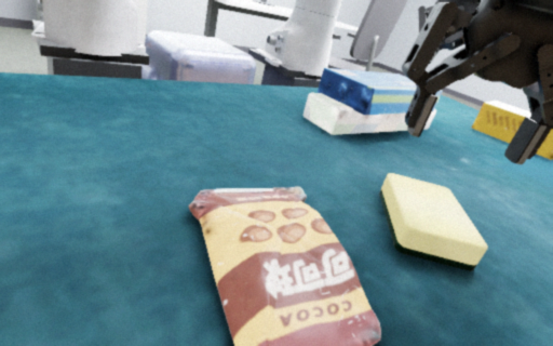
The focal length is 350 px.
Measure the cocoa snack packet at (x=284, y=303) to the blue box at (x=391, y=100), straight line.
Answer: 17 inches.
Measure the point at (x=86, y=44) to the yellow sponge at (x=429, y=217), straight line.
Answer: 23 inches.
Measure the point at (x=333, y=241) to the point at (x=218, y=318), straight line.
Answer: 4 inches.
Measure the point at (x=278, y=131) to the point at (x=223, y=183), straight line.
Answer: 7 inches.
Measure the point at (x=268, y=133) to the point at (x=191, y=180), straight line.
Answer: 7 inches.
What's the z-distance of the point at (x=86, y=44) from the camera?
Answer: 23 inches.
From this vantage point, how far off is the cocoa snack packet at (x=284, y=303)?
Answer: 8 inches.
